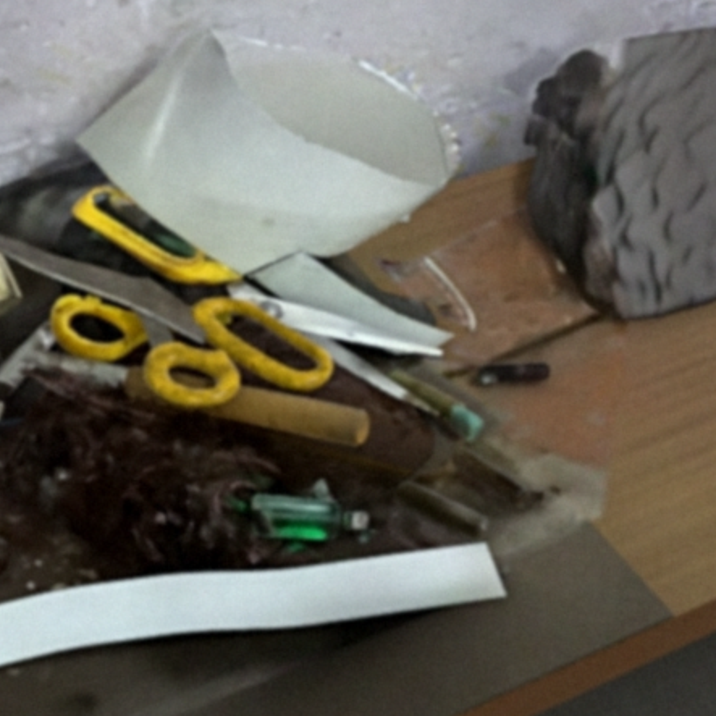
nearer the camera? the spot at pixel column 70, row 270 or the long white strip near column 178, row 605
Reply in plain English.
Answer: Of the spot at pixel column 70, row 270 and the long white strip near column 178, row 605, the shallower in depth is the long white strip near column 178, row 605.
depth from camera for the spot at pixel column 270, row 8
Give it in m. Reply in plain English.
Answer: The spot at pixel column 270, row 8 appears at a camera distance of 1.038 metres.
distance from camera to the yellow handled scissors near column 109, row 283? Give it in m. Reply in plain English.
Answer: The yellow handled scissors near column 109, row 283 appears at a camera distance of 0.911 metres.
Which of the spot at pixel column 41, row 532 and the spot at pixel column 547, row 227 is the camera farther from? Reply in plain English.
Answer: Between the spot at pixel column 41, row 532 and the spot at pixel column 547, row 227, the more distant from the lens is the spot at pixel column 547, row 227.
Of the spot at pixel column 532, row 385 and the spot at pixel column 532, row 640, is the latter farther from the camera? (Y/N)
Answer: N
